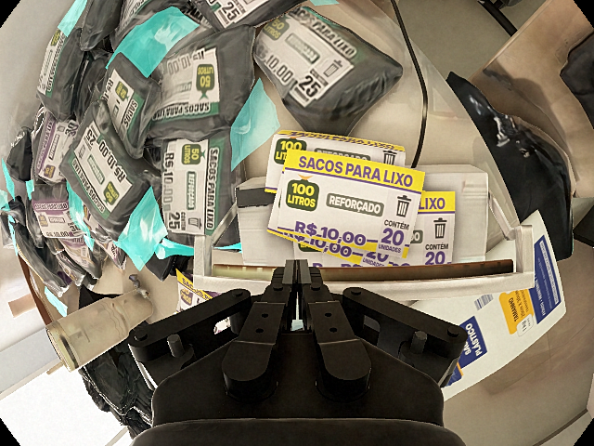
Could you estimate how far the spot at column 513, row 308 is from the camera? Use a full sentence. Relative to the camera, the spot at column 513, row 308 sits at a depth of 251mm.
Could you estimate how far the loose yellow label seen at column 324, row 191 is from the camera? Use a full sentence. Relative to the camera, the loose yellow label seen at column 324, row 191 sits at a depth of 252mm.
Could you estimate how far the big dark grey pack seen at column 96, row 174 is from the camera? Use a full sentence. Relative to the camera, the big dark grey pack seen at column 96, row 174 sits at a depth of 303mm.
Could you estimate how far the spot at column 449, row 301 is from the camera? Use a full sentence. Relative to the camera, the spot at column 449, row 301 sits at a depth of 277mm.
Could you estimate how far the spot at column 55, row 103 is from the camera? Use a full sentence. Relative to the camera, the spot at column 55, row 103 sits at a depth of 265mm.
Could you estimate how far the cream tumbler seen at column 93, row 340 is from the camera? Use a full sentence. Relative to the camera, the cream tumbler seen at column 93, row 340 sits at a depth of 305mm.
